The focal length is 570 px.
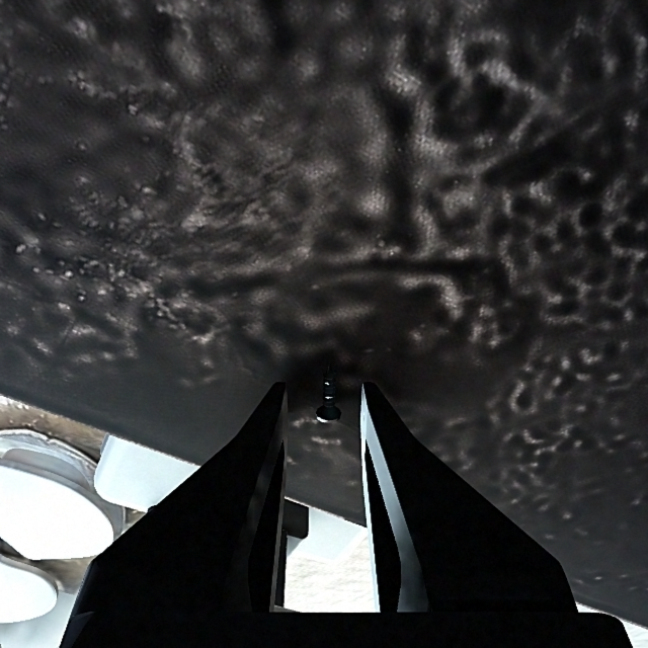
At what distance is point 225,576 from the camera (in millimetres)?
75

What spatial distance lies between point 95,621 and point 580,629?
0.059m

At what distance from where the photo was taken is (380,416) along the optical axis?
0.124 metres

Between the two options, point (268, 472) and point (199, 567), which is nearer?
point (199, 567)

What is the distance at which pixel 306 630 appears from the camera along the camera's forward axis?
69mm

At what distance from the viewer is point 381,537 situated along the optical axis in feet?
0.421

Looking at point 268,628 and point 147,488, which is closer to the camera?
point 268,628

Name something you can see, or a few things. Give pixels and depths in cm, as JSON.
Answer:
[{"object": "screw", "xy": [329, 413], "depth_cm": 14.6}]

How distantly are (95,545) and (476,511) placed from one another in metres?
1.289

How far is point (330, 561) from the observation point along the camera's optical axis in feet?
3.361

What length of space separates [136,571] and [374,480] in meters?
0.071

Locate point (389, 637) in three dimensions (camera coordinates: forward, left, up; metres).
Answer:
(0.069, -0.008, -0.038)

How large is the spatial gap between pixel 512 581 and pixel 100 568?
54mm

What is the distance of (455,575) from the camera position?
0.074 metres

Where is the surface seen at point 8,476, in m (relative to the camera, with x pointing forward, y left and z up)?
(1.037, 0.573, -0.277)

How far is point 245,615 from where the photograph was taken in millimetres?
70

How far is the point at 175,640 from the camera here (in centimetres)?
6.9

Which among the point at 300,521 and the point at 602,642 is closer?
the point at 602,642
